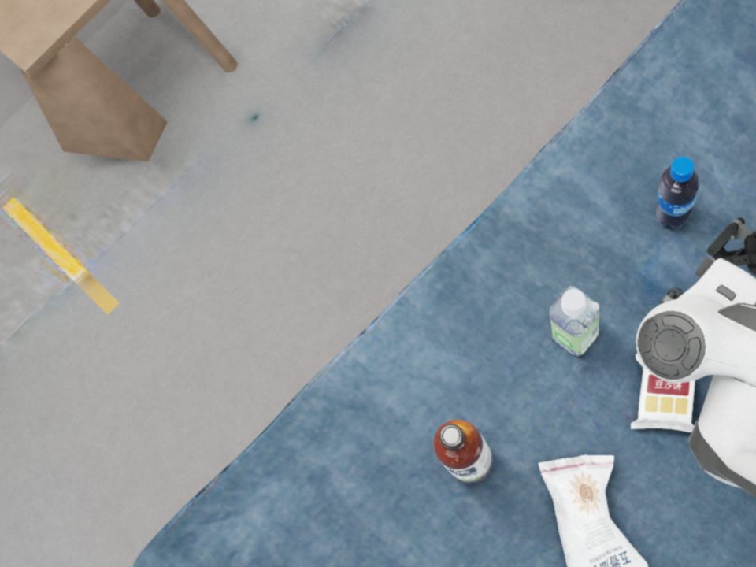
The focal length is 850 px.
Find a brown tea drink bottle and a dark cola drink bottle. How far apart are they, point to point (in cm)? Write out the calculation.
Brown tea drink bottle: pixel (468, 468), depth ≈ 112.8 cm
Dark cola drink bottle: pixel (672, 197), depth ≈ 123.4 cm
Gap in the image plane ≈ 47.9 cm
Depth gap = 123.4 - 112.8 = 10.6 cm
Distance = √(gap in the image plane² + depth gap²) = √(47.9² + 10.6²) = 49.1 cm
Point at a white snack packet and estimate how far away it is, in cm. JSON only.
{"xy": [591, 539], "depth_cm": 116.0}
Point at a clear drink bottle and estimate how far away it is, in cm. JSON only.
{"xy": [568, 335], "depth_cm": 121.2}
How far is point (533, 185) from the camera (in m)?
1.412
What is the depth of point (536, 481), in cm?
124.0
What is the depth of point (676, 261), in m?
1.319
